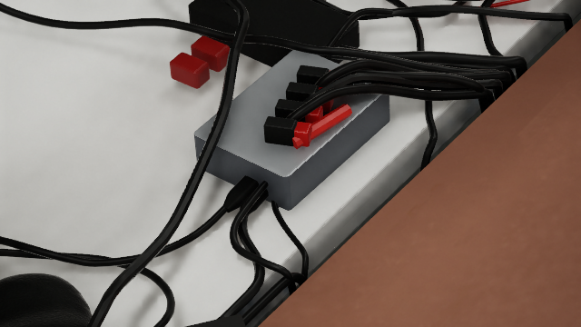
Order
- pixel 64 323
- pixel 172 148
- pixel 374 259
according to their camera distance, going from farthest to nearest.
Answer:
pixel 172 148 > pixel 374 259 > pixel 64 323

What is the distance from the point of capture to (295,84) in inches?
45.24

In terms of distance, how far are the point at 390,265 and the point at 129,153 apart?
168 millimetres

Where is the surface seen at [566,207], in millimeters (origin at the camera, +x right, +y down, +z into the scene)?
(138, 22, 1112)

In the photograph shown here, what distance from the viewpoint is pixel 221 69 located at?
3.967 ft

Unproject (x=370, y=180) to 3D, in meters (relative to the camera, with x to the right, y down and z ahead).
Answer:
(0.041, 0.009, 1.146)

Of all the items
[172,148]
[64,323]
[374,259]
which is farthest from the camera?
[172,148]

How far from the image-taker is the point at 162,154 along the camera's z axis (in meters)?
1.168

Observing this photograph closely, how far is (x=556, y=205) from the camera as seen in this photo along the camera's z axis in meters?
1.113

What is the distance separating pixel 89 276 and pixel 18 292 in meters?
0.064

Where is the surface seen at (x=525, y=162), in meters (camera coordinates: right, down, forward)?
(0.120, -0.001, 1.140)

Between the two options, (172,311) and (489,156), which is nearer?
(172,311)

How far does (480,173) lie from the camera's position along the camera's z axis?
3.722 feet

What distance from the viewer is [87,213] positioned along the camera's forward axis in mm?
1136

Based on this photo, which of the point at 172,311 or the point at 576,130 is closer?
the point at 172,311

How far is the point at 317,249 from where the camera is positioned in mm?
1125

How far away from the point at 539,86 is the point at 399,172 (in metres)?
0.090

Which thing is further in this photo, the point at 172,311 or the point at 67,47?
the point at 67,47

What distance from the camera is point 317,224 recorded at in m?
1.120

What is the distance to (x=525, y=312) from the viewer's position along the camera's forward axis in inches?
41.60

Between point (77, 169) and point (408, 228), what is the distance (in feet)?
0.597

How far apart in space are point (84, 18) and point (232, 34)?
10.3cm

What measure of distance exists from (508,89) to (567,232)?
0.117m
